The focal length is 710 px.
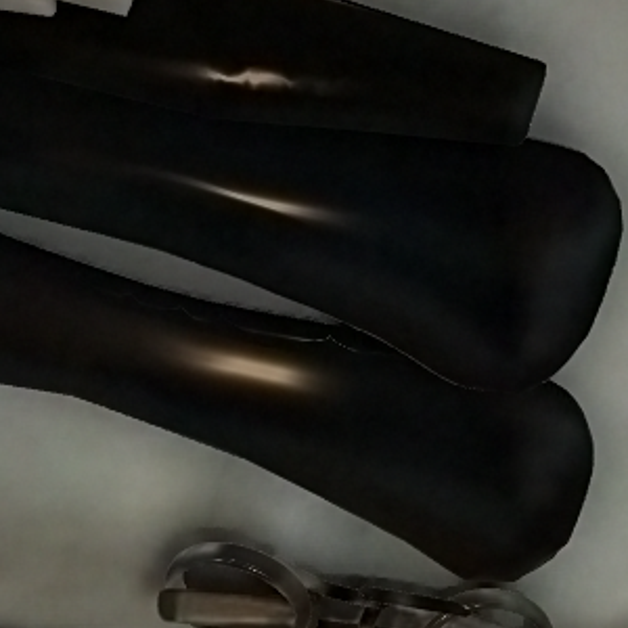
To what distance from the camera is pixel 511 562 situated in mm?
115

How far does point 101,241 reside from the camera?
0.10 m

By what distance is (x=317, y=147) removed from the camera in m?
0.09

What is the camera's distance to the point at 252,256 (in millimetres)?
96

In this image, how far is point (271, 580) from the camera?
0.389ft

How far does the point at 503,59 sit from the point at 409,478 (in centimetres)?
6.2

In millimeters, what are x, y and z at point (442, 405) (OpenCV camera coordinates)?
(20, 14, 105)

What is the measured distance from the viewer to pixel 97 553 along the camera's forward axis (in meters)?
0.13

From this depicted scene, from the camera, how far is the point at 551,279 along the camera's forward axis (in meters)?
0.09

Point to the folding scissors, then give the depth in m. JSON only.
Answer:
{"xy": [365, 612], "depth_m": 0.127}

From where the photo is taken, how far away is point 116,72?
0.278ft

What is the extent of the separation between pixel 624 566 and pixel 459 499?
0.139ft

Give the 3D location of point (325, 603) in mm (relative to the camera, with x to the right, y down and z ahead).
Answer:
(2, 54, 128)

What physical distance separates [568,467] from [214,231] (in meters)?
0.07
